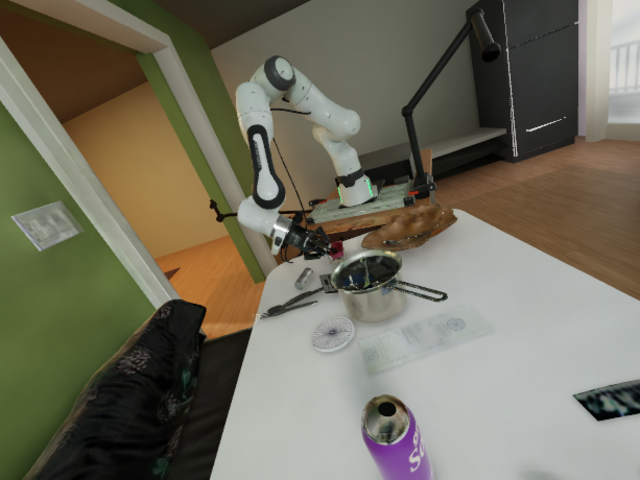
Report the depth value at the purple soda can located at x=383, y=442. around 294 mm
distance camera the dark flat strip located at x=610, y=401 around 353 mm
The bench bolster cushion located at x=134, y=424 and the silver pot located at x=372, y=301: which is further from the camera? the bench bolster cushion
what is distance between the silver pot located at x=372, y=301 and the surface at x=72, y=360 around 934 mm
